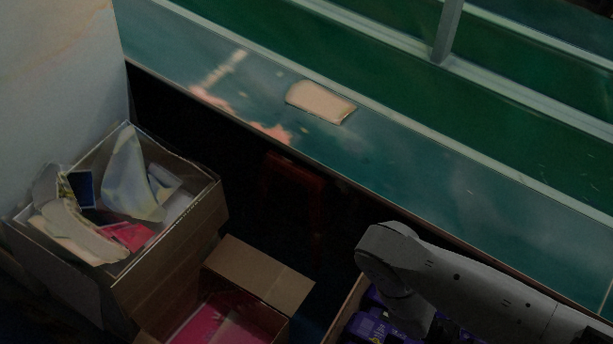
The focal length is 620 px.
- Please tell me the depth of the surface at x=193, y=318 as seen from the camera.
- Roughly 2.27 m
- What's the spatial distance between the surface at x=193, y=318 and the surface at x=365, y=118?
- Roughly 0.96 m
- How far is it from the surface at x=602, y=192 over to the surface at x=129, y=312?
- Roughly 1.51 m
